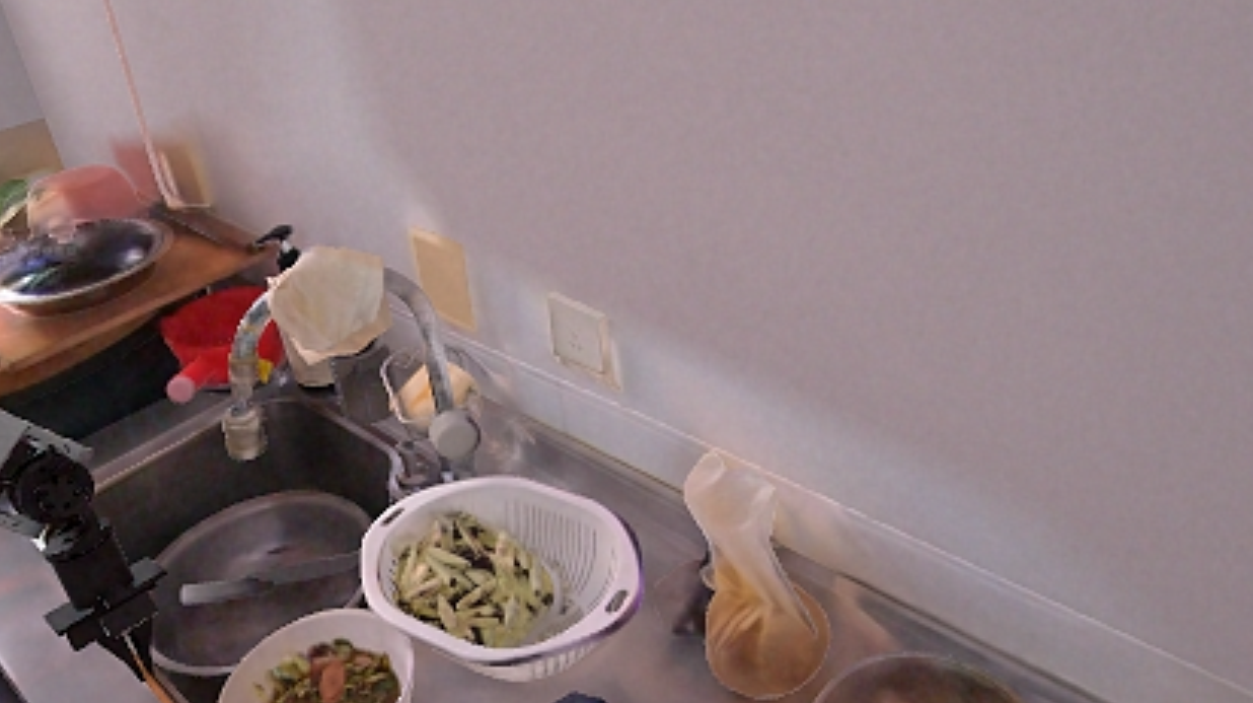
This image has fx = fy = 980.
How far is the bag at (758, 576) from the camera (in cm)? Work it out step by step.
Physical size ≈ 21.2 cm
Edges: (744, 468), (775, 696)
Size in the image = √((775 - 744)² + (696 - 468)²) = 230 px
Depth = focal length × physical size / size in the image = 980 × 21.2 / 230 = 90.3 cm
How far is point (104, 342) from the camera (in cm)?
145.3
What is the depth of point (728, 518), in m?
0.955
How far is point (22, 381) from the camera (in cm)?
137.8
